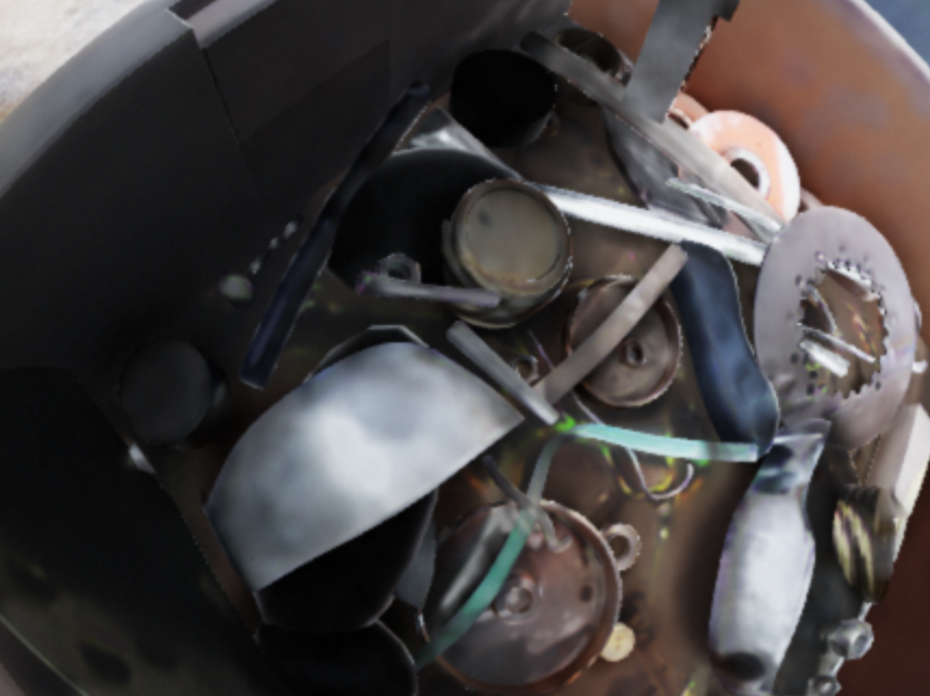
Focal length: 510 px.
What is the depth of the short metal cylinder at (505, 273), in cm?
15.3
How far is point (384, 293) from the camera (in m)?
0.13
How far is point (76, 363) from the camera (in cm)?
11.6
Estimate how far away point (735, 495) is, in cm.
15.3
